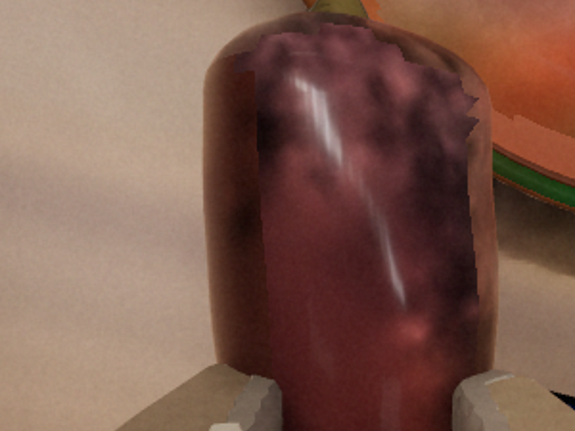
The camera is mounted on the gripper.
**Question:** How far from the camera would you say the surface at x=340, y=123 is? Use inches. Roughly is fine.
**Answer:** 6

**Question:** need distance the surface at x=81, y=133 to the surface at x=374, y=33
Use inches. Roughly is fine.
**Answer:** 5

**Question:** Next, the distance between the surface at x=112, y=340 and the surface at x=273, y=230. Use inches. Roughly is fine.
**Answer:** 5

**Question:** How far is the surface at x=374, y=33 from where the picture was taken? Use inches. Roughly is fine.
**Answer:** 6

**Question:** How far from the surface at x=340, y=123 is the surface at x=334, y=345? Use inches. Roughly is fine.
**Answer:** 1

**Question:** Which is further off, the surface at x=112, y=340 or the surface at x=273, y=230?
**Answer:** surface at x=112, y=340

